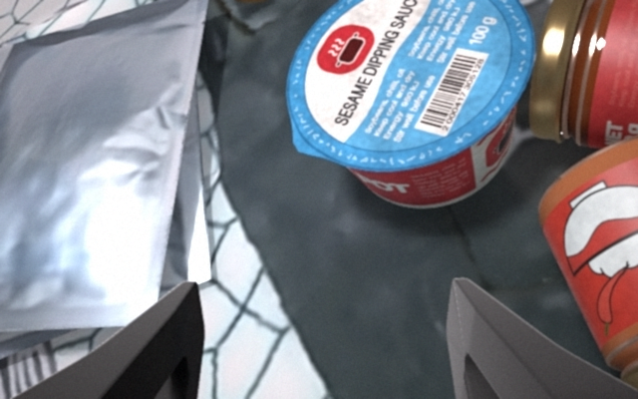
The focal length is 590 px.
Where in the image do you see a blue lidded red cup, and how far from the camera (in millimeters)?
(434,139), 173 millimeters

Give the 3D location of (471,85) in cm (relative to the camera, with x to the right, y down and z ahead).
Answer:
(4.6, -3.4, 17.7)

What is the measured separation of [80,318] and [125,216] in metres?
0.04

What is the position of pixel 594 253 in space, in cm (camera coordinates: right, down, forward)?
(6.9, 1.4, 14.8)

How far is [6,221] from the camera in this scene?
239 mm

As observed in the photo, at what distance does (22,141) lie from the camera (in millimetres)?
255

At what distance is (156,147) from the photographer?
0.25 m

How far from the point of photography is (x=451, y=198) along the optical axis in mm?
207

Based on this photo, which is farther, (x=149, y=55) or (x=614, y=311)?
(x=149, y=55)

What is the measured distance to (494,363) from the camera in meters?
0.09

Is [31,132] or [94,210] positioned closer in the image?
[94,210]

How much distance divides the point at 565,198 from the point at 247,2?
19.8 centimetres

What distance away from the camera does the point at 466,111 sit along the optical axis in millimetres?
173

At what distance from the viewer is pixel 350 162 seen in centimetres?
18.0

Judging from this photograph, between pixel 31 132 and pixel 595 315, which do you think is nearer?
pixel 595 315

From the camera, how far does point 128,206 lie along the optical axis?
23.3cm

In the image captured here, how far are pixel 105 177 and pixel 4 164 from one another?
0.05 meters

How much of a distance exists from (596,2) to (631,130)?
0.04m
